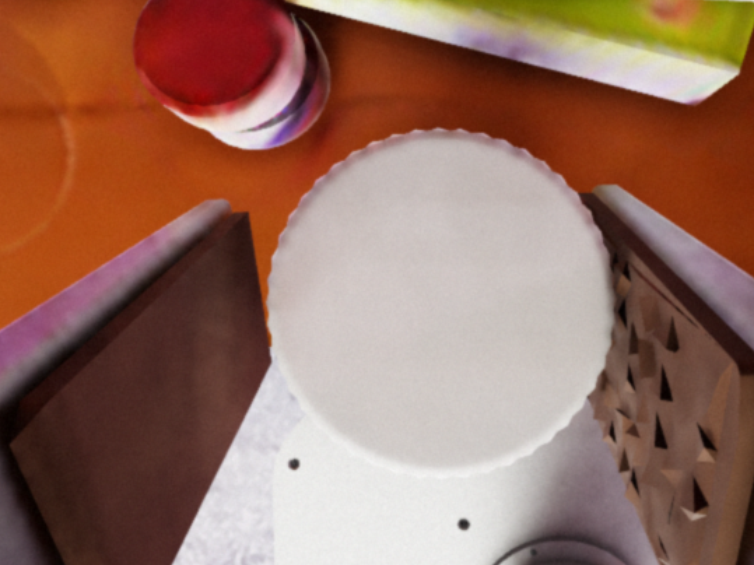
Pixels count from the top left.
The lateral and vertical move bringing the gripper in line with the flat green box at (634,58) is 0.04 m to the right and 0.03 m up.
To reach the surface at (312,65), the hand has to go left.
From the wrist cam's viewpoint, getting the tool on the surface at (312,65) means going up.
